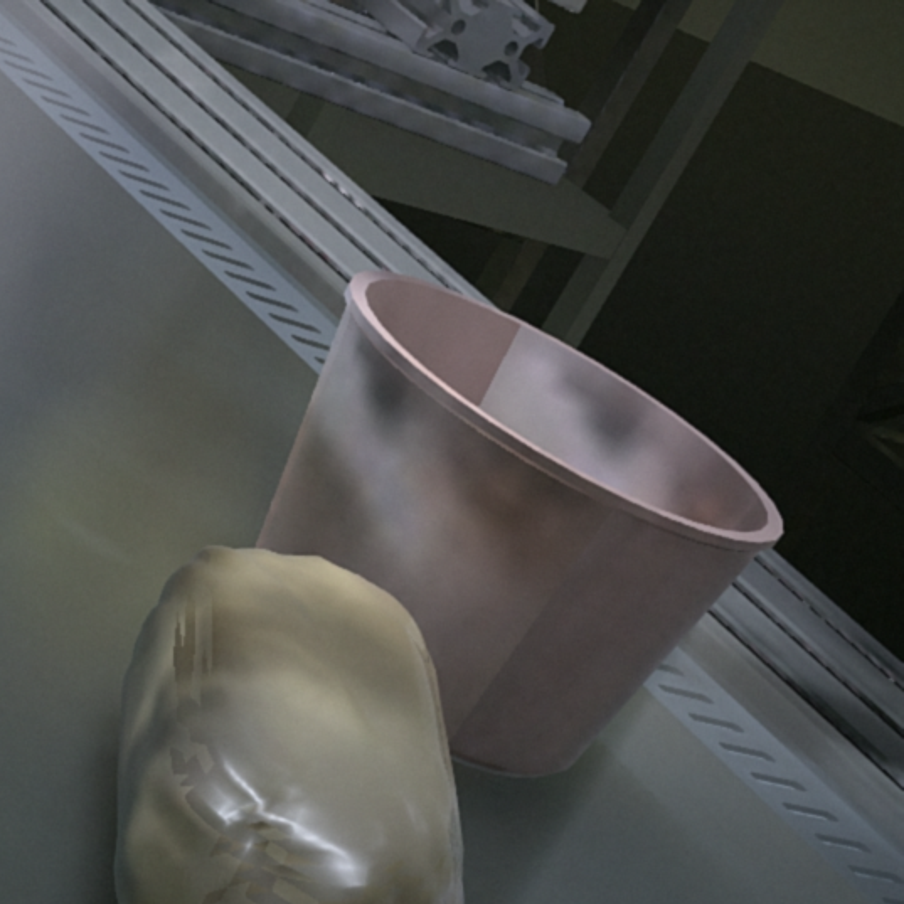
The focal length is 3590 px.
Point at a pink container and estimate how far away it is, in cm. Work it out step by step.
Position in the image: (467, 485)
Opposite edges: (324, 363), (656, 668)
Apparent size = sqrt((656 - 324)^2 + (668 - 363)^2) = 451 px
Actual size: about 8.2 cm
Depth = focal length * actual size / apparent size = 3590 * 8.2 / 451 = 65.3 cm
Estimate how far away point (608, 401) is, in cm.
70.8
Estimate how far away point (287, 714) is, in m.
0.520
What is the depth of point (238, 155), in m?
1.035
